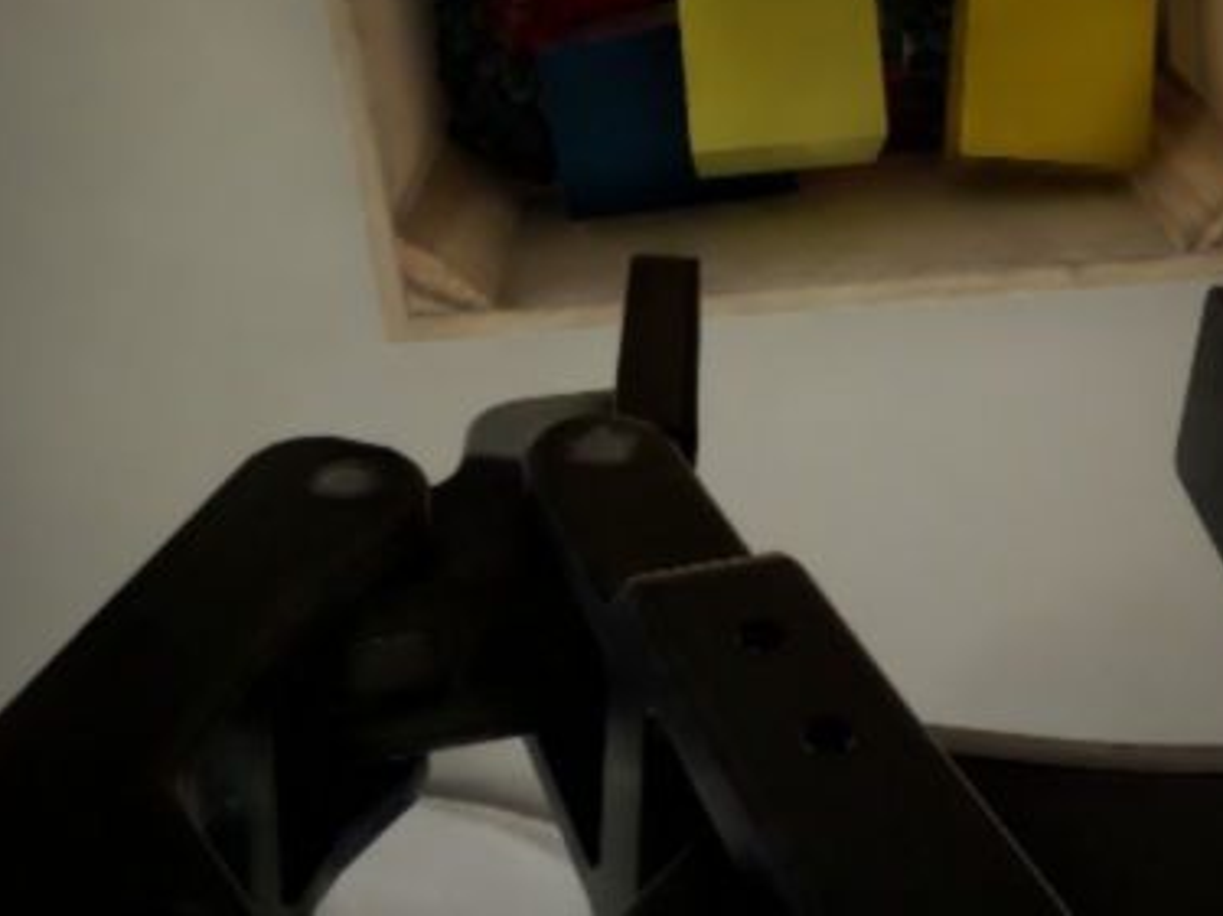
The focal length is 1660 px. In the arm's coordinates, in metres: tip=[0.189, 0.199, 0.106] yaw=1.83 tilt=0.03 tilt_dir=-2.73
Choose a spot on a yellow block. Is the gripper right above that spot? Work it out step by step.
Yellow block: at (1071, 70)
Going straight down, the gripper lands at: (866, 137)
Offset right in the picture ~ 0.034 m
Offset up in the picture ~ 0.007 m
Picture right, in the arm's axes = (cos(yaw), sin(yaw)) = (cos(1.83), sin(1.83)) = (-0.256, 0.967)
Picture up, in the arm's axes = (-sin(yaw), cos(yaw)) = (-0.967, -0.256)
Move = offset right * picture right + offset up * picture up = 0.034 * (-0.256, 0.967) + 0.007 * (-0.967, -0.256) = (-0.015, 0.031) m
Target = tip + move = (0.189, 0.199) + (-0.015, 0.031) = (0.174, 0.230) m
Distance to move = sqrt((-0.015)**2 + 0.031**2) = 0.034 m
Lined up (within 0.02 m)? 0.034 >= 0.02, so no
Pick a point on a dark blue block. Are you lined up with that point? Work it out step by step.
Dark blue block: at (618, 109)
Going straight down, the gripper lands at: (866, 137)
Offset right in the picture ~ -0.036 m
Offset up in the picture ~ -0.005 m
Picture right, in the arm's axes = (cos(yaw), sin(yaw)) = (cos(1.83), sin(1.83)) = (-0.256, 0.967)
Picture up, in the arm's axes = (-sin(yaw), cos(yaw)) = (-0.967, -0.256)
Move = offset right * picture right + offset up * picture up = -0.036 * (-0.256, 0.967) + (-0.005) * (-0.967, -0.256) = (0.014, -0.034) m
Target = tip + move = (0.189, 0.199) + (0.014, -0.034) = (0.203, 0.165) m
Distance to move = sqrt(0.014**2 + (-0.034)**2) = 0.037 m
Lined up (within 0.02 m)? 0.037 >= 0.02, so no
